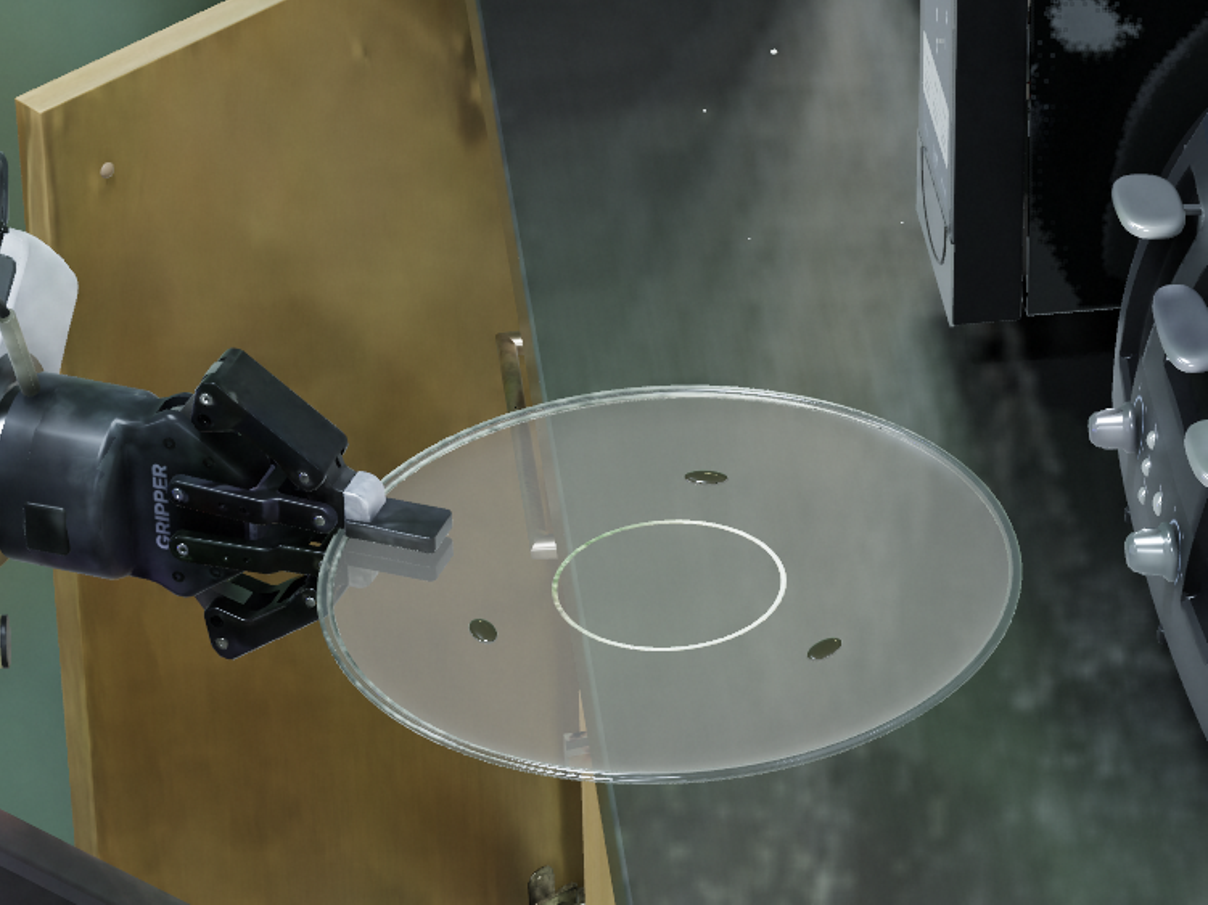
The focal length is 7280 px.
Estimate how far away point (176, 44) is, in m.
3.335
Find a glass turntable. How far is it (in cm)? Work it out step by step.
Position in the image: (724, 650)
Endpoints: (316, 585), (1021, 585)
Apparent span = 1021 − 316 = 705 px
Physical span ≈ 26.4 cm
Distance from the camera = focal length × physical span ÷ apparent span = 7280 × 26.4 ÷ 705 = 272.6 cm
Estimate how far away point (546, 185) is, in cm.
313.2
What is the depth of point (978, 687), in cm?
280.5
